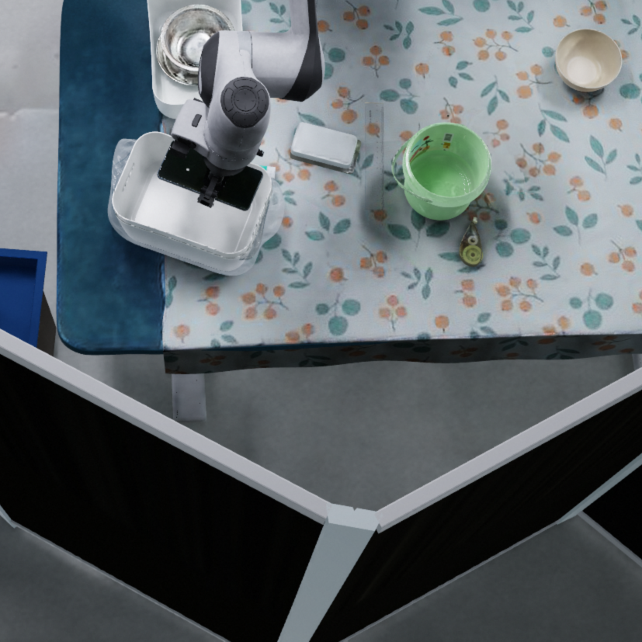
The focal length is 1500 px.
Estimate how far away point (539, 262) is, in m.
2.55
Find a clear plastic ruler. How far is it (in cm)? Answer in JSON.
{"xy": [371, 156], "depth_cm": 260.9}
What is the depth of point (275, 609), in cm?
217.6
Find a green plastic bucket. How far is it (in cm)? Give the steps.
Location: (463, 161)
Opposite edges: (408, 202), (477, 134)
Size in the image = √((477 - 408)² + (202 - 134)²) = 97 px
True size ≈ 16.7 cm
Depth = focal length · true size / size in the image = 1500 · 16.7 / 97 = 258.2 cm
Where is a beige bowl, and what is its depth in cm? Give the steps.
Location: (584, 67)
Opposite edges: (555, 60), (621, 60)
Size in the image = 621 - 555 = 66 px
True size ≈ 11.9 cm
Depth = focal length · true size / size in the image = 1500 · 11.9 / 66 = 270.5 cm
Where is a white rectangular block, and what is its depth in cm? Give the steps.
Location: (328, 141)
Opposite edges: (293, 139), (357, 156)
Size in the image = √((357 - 293)² + (156 - 139)²) = 66 px
True size ≈ 11.6 cm
Depth = focal length · true size / size in the image = 1500 · 11.6 / 66 = 263.6 cm
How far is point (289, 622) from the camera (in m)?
2.19
